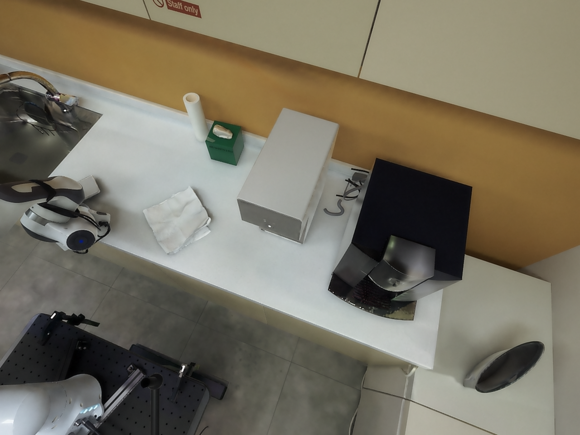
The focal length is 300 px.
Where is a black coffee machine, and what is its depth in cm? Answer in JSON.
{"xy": [418, 245], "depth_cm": 75.0}
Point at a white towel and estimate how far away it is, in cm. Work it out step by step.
Position in the image: (176, 227)
Edge pixels: (154, 234), (203, 207)
Size in the image = sqrt((203 - 154)^2 + (234 - 207)^2) = 56 px
True size ≈ 19.8 cm
Distance = focal length * true size / size in the image = 300 * 19.8 / 56 = 106.1 cm
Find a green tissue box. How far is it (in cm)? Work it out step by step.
Position in the image: (215, 144)
Edge pixels: (198, 136), (243, 147)
Size in the image = sqrt((243 - 198)^2 + (147 - 136)^2) = 46 px
True size ≈ 19.0 cm
Distance = focal length * true size / size in the image = 300 * 19.0 / 46 = 123.9 cm
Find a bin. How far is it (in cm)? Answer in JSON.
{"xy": [485, 373], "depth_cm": 105.3}
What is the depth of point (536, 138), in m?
0.838
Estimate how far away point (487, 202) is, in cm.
112.1
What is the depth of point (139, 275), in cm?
188.9
